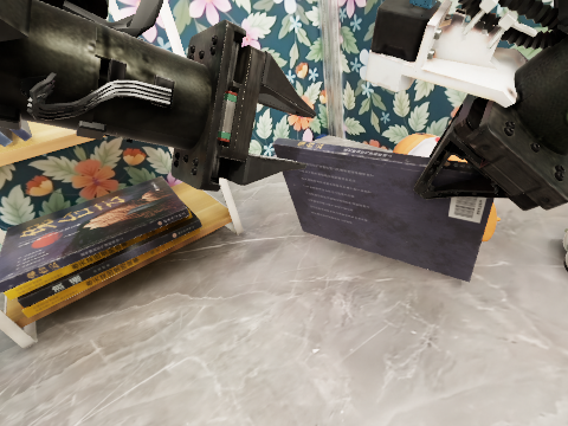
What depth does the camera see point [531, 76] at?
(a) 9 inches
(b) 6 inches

b

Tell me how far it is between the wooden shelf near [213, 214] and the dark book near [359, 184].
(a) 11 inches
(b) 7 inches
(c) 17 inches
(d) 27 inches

a

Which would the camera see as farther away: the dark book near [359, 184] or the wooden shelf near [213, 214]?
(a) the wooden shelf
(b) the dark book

a

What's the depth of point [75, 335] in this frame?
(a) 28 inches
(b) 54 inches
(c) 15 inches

c

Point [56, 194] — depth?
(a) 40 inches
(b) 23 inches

b

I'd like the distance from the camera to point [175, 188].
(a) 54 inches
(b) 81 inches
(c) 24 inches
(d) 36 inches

c

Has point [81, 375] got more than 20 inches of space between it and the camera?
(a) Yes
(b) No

b

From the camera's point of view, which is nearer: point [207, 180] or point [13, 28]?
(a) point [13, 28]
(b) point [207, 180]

a

